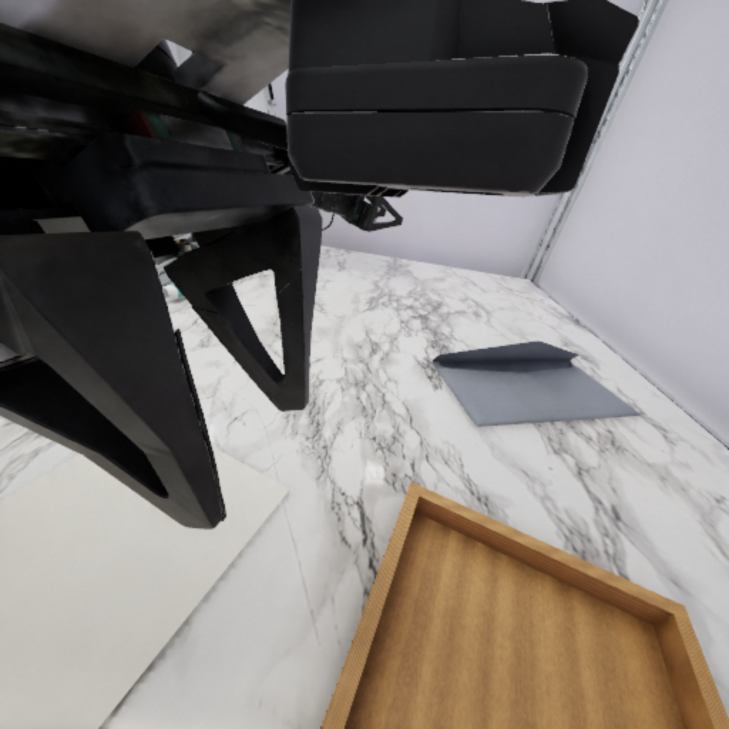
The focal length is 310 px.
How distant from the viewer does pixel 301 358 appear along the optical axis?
12.4 cm

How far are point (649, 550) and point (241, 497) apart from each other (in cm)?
29.2

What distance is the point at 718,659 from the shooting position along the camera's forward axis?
0.176m

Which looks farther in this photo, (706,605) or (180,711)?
(706,605)

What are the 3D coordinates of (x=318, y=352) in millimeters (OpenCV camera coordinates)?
(-56, -15, 379)

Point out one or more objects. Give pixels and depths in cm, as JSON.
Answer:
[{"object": "grey envelope", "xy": [494, 375], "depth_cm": 38.6}, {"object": "wooden tray wall", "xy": [642, 607], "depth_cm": 17.5}]

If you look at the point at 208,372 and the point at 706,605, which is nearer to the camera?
the point at 706,605

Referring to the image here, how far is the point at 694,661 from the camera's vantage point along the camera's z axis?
6.01 inches

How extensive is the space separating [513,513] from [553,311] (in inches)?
20.99

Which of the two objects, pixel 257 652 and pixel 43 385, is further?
pixel 257 652

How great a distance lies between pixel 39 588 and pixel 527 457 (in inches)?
13.25

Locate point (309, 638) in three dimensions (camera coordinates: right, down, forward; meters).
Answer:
(-0.028, 0.138, 0.158)

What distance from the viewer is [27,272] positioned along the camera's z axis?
43mm

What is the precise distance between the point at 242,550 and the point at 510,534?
162 millimetres

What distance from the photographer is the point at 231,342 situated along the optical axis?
133 millimetres

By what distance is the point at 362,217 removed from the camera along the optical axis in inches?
23.14

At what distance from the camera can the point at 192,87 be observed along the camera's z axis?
0.247 feet

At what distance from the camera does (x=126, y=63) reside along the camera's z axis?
0.197 ft
